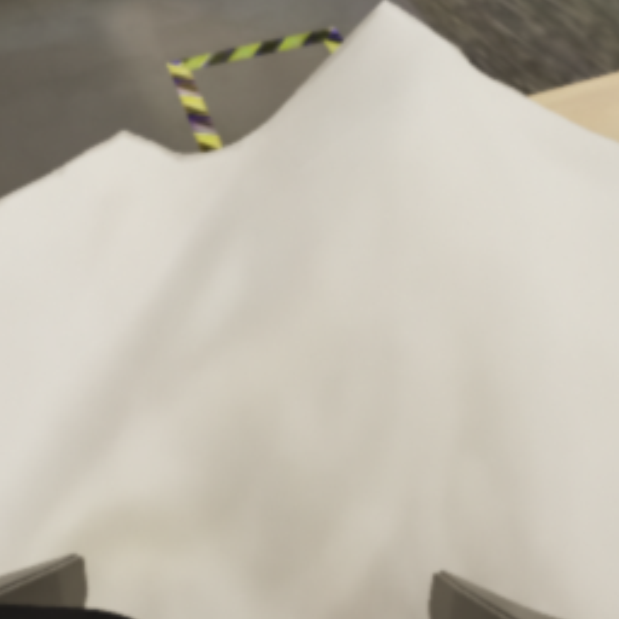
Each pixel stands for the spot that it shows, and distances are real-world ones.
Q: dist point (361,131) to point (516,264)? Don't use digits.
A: sixty millimetres
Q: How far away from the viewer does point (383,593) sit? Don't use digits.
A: one hundred seventy-eight millimetres
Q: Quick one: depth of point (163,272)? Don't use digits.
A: two hundred thirty-five millimetres
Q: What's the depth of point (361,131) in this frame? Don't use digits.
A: two hundred twelve millimetres
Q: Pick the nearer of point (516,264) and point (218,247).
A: point (516,264)
